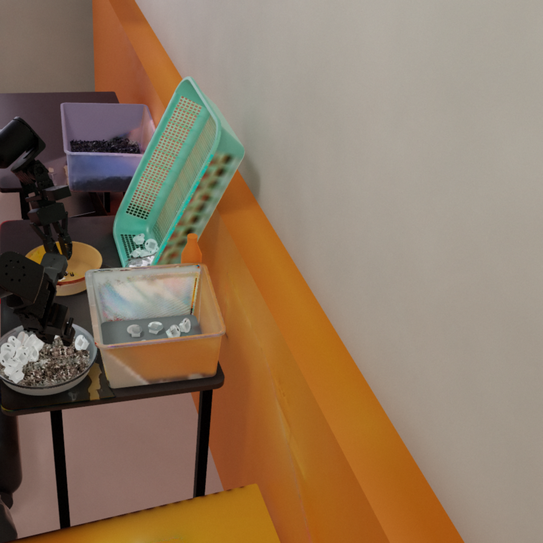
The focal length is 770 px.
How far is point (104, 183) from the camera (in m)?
2.456
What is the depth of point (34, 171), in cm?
195.5
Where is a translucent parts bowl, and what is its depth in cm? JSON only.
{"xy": [73, 381], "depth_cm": 168.3}
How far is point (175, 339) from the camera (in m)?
1.672
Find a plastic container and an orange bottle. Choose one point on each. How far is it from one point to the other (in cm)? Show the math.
Plastic container: at (128, 361), depth: about 168.3 cm
Orange bottle: at (192, 248), depth: about 191.4 cm
Gap across the image: about 28.0 cm
Depth gap = 191.4 - 168.3 = 23.1 cm
Total distance = sqrt(gap across the image^2 + depth gap^2) = sqrt(28.0^2 + 23.1^2) = 36.3 cm
